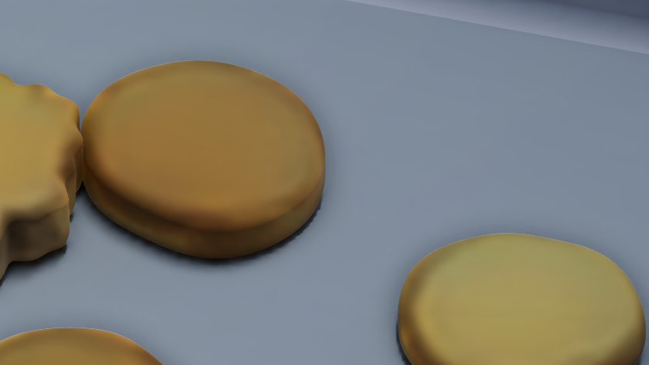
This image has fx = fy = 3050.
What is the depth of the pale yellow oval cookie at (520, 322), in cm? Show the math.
True span: about 4.2 cm
Edges: (398, 322), (645, 322)
Span in the image = 645 - 398 = 247 px
Depth = focal length * true span / span in the image = 3050 * 4.2 / 247 = 51.9 cm
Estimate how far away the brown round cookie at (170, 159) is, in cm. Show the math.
True span: about 4.3 cm
Edges: (82, 159), (325, 159)
Span in the image = 325 - 82 = 243 px
Depth = focal length * true span / span in the image = 3050 * 4.3 / 243 = 54.0 cm
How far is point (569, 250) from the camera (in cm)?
52.9
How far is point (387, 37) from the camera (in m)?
0.578
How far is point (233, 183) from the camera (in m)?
0.536
